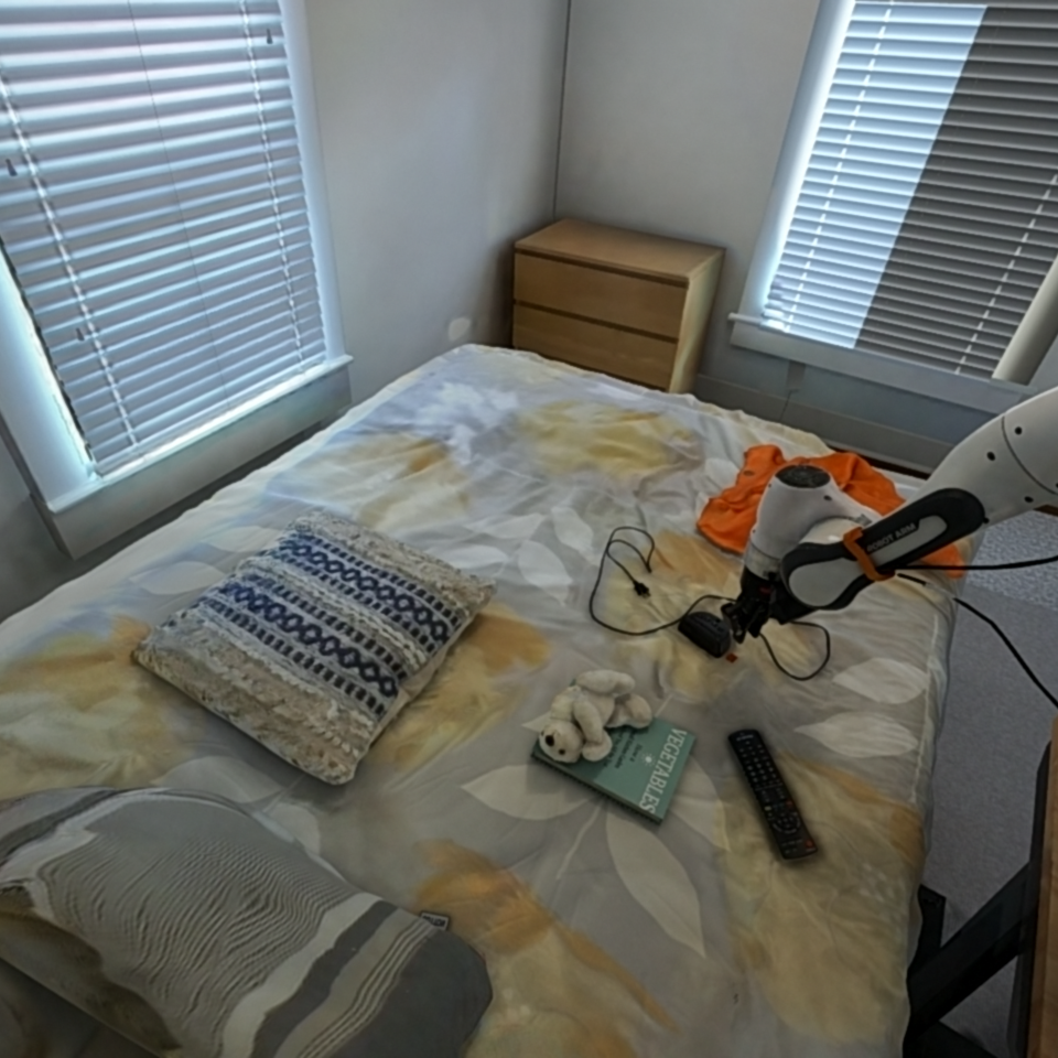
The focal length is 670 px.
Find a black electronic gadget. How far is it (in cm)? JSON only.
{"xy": [703, 634], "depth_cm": 126.2}
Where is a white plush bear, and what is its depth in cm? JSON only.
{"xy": [582, 718], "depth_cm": 101.5}
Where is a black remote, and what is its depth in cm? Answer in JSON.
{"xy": [760, 784], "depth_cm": 103.4}
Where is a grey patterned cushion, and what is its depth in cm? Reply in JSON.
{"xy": [130, 880], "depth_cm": 72.8}
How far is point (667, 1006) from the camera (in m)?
0.83
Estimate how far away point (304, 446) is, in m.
1.84
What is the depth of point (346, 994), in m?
0.66
